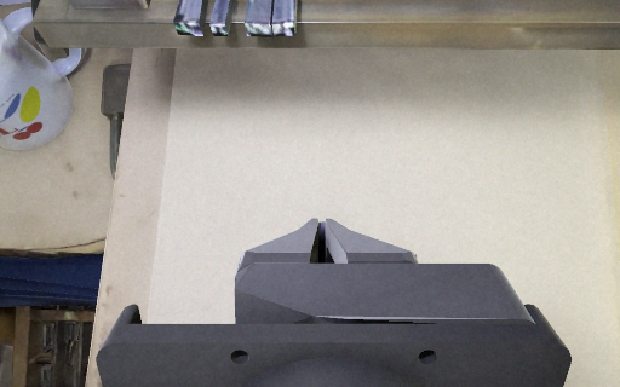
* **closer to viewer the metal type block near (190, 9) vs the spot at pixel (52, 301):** The metal type block near (190, 9)
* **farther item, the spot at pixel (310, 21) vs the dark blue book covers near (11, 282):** The dark blue book covers near (11, 282)
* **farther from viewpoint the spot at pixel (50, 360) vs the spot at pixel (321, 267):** The spot at pixel (50, 360)
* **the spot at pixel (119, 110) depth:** 39 centimeters
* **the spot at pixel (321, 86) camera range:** 28 centimeters
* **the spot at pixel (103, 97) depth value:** 40 centimeters
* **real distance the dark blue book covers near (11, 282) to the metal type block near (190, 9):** 42 centimeters
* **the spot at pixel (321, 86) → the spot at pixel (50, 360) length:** 53 centimeters
